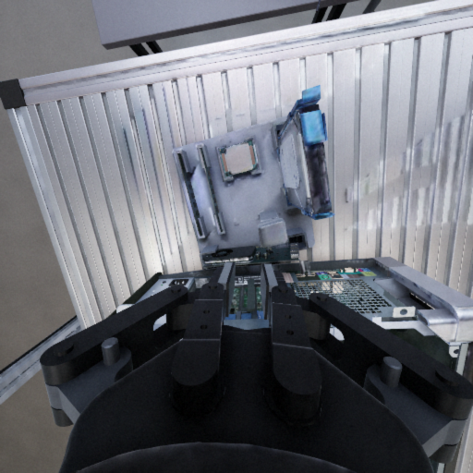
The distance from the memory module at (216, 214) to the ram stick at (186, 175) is 81mm.
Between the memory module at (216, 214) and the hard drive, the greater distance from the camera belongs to the memory module.
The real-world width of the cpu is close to 53mm.
